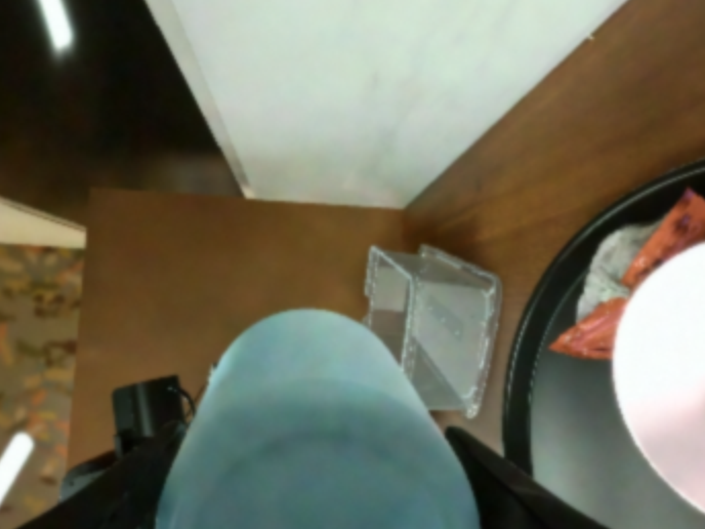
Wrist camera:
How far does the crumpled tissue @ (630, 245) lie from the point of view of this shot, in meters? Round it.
approximately 0.28 m

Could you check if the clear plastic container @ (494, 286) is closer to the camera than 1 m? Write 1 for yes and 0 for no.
1

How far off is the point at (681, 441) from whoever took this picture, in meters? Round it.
approximately 0.22 m

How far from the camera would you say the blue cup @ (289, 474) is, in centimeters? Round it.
approximately 6 cm

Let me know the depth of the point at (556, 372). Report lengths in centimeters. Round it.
approximately 37 cm

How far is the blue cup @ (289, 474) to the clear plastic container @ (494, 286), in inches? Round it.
approximately 18 in

